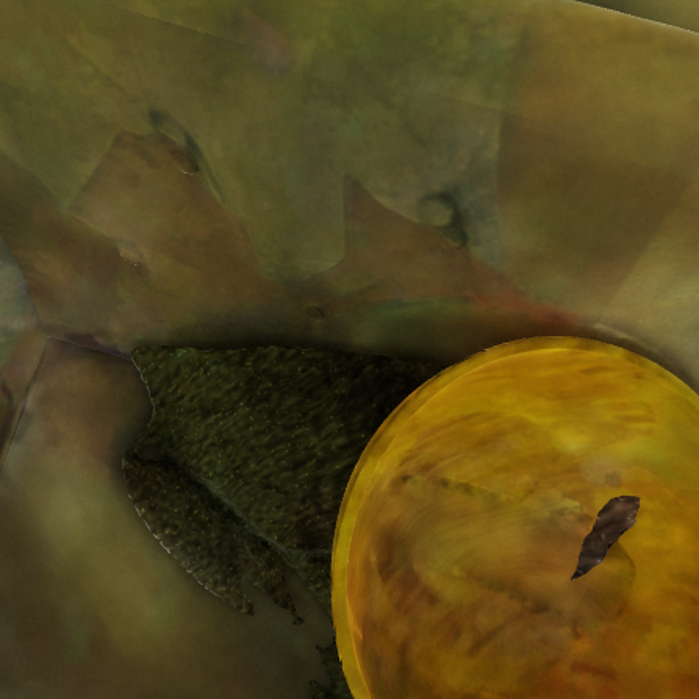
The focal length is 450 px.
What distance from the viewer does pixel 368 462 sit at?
238 mm

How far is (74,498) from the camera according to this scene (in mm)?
410

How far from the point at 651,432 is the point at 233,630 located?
15.21 inches

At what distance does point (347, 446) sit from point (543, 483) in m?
0.172

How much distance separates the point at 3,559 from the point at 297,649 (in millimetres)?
293

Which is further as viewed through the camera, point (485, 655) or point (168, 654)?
point (168, 654)

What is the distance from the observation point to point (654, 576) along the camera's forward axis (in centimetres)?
32.8

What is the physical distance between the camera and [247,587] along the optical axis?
15.64 inches

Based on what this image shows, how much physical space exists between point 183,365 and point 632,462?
37.5 cm

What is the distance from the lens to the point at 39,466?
420mm

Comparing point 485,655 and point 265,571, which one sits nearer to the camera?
point 485,655

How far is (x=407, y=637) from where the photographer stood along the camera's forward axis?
1.016ft

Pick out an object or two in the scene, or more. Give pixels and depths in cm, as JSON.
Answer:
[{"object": "dark cloth", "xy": [296, 424], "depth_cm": 36.8}, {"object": "yellow bowl", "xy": [655, 657], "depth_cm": 30.1}]

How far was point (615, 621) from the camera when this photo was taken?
0.329 meters

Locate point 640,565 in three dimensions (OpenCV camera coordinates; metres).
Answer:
(0.223, 0.172, 0.337)

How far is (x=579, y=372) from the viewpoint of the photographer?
311 millimetres

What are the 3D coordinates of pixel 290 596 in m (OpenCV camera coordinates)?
(-0.057, 0.238, 0.397)
